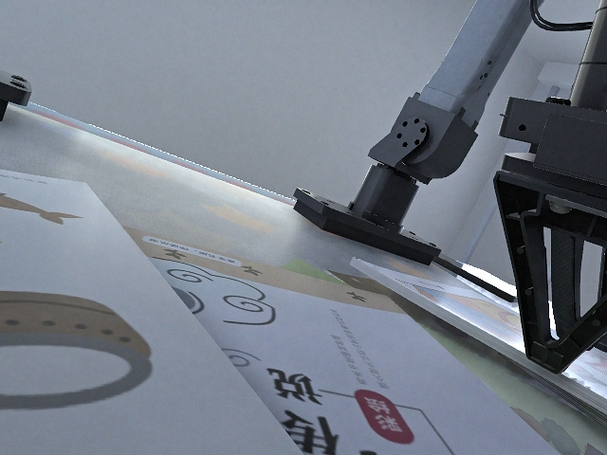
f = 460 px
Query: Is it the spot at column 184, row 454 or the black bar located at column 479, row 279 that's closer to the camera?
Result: the spot at column 184, row 454
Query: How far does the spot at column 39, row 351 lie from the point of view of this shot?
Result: approx. 6.7 cm
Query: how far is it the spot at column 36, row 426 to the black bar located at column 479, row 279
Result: approx. 61.7 cm
